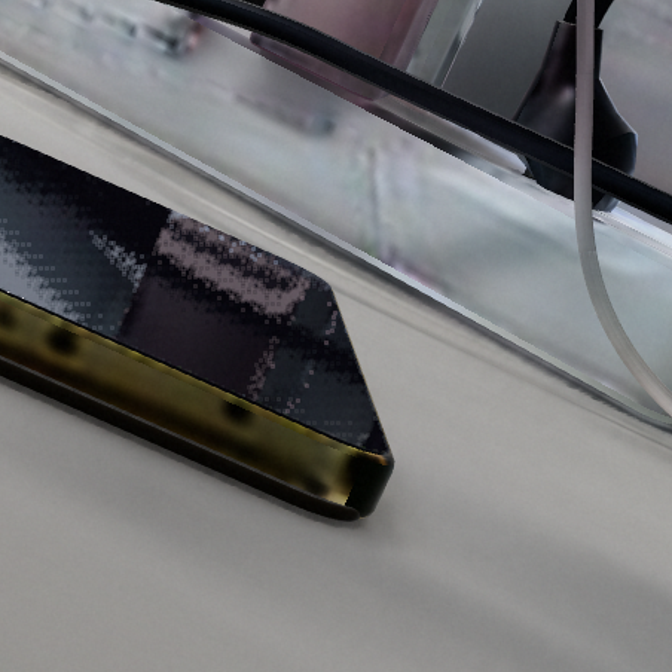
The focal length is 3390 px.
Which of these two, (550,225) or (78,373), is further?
(550,225)

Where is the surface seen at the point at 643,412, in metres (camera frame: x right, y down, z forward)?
(0.066, 0.017, 0.733)

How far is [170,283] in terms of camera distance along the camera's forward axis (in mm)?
547

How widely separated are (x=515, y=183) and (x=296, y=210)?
0.058 m

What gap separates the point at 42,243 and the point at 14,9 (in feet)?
1.047

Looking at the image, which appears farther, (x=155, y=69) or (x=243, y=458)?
(x=155, y=69)

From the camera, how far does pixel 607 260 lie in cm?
73.9

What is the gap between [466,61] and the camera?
35.25 inches

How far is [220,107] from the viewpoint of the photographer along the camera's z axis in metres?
0.801

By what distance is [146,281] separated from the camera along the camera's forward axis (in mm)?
537

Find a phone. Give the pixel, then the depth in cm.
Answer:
[196,308], 53.4 cm

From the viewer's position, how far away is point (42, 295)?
0.485 metres

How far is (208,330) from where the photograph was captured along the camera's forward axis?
51.9cm

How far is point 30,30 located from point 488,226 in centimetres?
14.4

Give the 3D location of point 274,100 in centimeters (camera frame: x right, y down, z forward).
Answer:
(-1.4, -5.5, 79.3)

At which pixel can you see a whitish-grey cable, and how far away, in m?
[650,387], 0.695 m

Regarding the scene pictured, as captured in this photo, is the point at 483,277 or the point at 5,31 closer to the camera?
the point at 483,277

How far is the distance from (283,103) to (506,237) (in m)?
0.070

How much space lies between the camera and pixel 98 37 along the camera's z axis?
2.701 feet
